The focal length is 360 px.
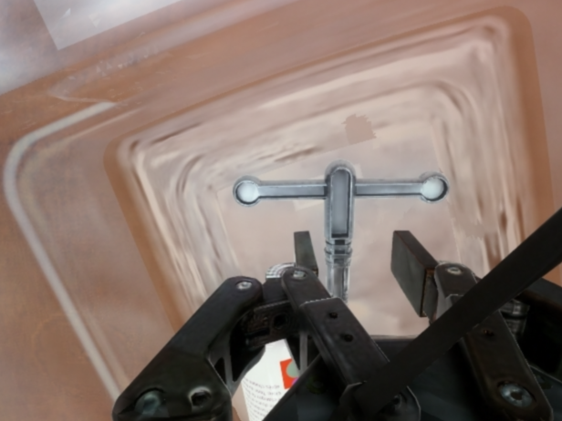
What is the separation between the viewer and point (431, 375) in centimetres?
8.4

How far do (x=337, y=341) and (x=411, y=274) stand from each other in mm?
72

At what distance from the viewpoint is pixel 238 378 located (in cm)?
11.0

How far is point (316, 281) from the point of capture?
0.117 metres

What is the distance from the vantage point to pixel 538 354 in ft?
0.381

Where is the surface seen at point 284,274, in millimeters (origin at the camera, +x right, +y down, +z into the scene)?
(1, 22, 121)

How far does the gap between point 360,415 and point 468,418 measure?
2.6 cm

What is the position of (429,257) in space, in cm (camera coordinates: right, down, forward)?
(5.7, 1.8, 13.8)

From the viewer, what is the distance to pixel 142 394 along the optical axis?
77 millimetres

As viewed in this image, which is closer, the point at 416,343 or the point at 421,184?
the point at 416,343

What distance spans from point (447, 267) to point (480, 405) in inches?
2.28

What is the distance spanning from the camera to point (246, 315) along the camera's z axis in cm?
11.4

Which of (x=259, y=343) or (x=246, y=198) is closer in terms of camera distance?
(x=259, y=343)

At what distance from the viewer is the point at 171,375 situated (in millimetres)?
81

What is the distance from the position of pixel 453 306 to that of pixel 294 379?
0.519ft

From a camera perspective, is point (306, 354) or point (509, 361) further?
point (306, 354)

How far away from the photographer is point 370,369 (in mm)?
76
